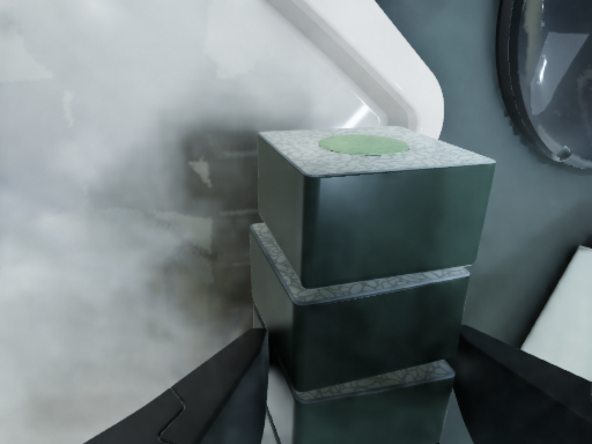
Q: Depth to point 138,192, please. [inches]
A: Approximately 5.1 in
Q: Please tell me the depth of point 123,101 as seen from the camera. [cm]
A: Approximately 11.9 cm
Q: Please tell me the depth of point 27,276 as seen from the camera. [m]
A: Approximately 0.130 m
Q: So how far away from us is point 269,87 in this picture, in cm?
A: Approximately 12.9 cm
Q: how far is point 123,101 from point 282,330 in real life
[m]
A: Approximately 0.074 m
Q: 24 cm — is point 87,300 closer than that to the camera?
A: Yes
